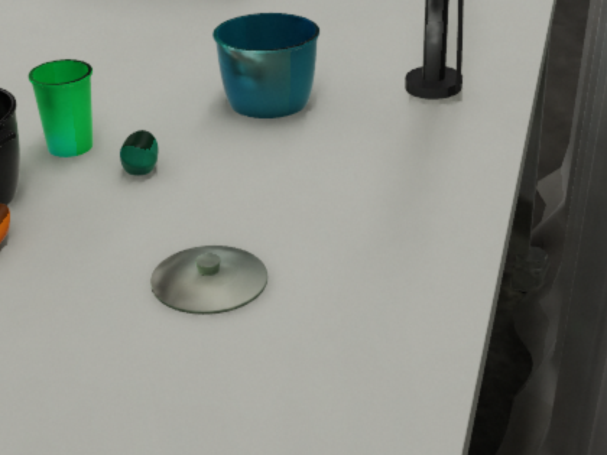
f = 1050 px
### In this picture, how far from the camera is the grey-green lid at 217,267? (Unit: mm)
807

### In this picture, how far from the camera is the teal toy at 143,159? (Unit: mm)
952

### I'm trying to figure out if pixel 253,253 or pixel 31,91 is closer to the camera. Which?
pixel 253,253

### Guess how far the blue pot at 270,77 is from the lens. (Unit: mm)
1031

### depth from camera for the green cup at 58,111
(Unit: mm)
969

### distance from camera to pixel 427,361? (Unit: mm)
731

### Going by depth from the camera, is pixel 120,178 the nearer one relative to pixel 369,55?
yep

